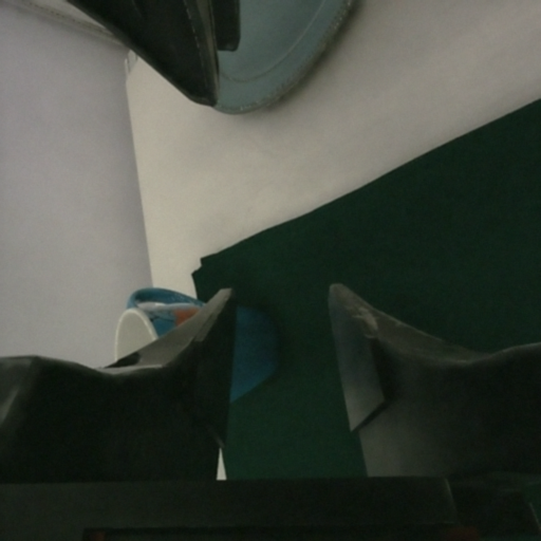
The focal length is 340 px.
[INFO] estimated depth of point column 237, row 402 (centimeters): 31.3
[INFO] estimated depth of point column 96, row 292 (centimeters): 44.0
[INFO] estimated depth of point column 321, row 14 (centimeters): 20.7
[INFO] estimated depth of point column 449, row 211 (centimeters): 16.2
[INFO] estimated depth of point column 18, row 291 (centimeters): 38.6
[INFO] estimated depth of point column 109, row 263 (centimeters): 45.7
